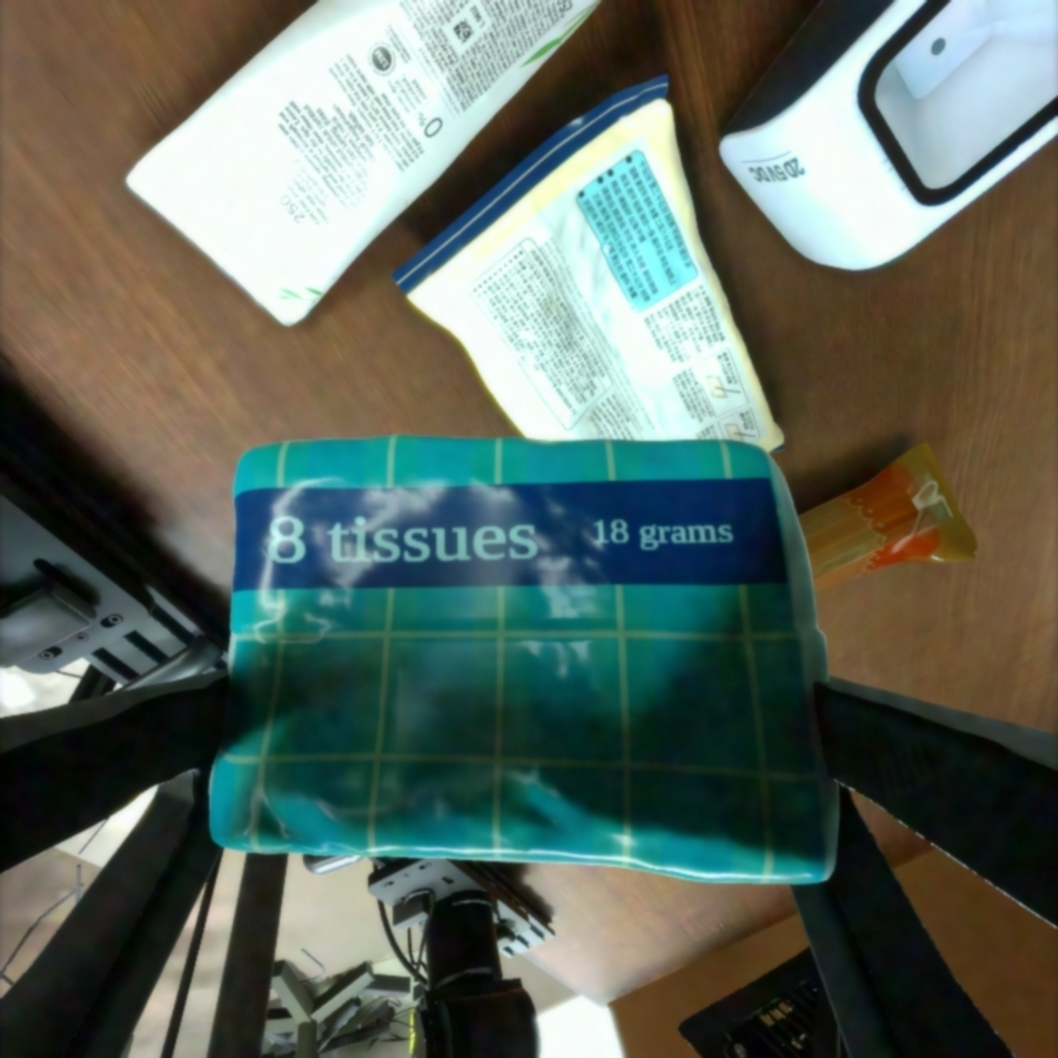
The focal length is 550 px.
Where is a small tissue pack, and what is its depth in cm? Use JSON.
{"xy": [628, 613], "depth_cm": 6.7}
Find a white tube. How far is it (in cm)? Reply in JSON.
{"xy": [412, 106], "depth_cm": 19.5}
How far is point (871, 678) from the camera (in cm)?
54.2
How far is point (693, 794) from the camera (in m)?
0.061
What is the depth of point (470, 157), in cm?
23.9
